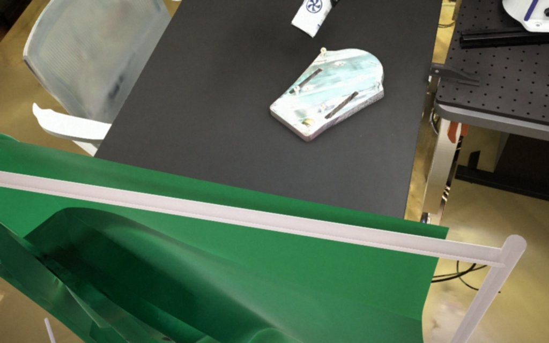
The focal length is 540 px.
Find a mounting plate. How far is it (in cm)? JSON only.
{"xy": [326, 81], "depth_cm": 122.2}
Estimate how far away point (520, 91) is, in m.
1.150
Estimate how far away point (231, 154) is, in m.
1.160
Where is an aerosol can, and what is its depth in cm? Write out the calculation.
Location: (316, 10)
Edge pixels: (300, 7), (323, 21)
Size in pixels = sqrt((323 - 300)^2 + (21 - 7)^2) = 27 px
Real size ≈ 6.0 cm
Depth = focal length * real size / size in pixels = 540 * 6.0 / 27 = 120.0 cm
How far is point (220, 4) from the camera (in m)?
1.450
